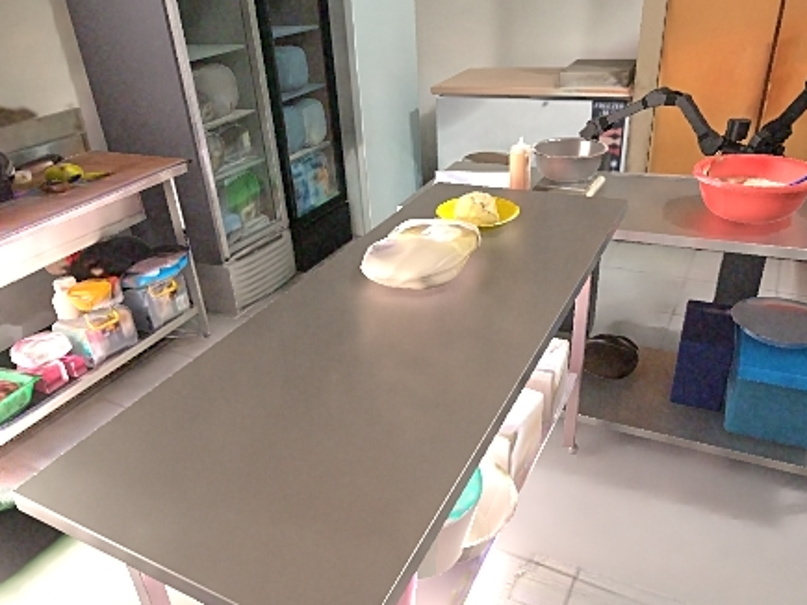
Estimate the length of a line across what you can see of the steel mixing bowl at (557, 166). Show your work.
Real span ~ 19.9 cm
Opposite edges: (536, 159), (601, 159)
Span in pixels = 601 - 536 = 65 px
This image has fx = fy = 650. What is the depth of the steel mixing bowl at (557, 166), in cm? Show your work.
Depth = focal length * real span / span in pixels = 650 * 19.9 / 65 = 199.0 cm
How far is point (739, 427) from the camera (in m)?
2.089
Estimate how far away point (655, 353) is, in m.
2.555
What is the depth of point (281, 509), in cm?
89.0
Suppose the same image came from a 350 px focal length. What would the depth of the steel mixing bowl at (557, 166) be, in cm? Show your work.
Depth = focal length * real span / span in pixels = 350 * 19.9 / 65 = 107.2 cm
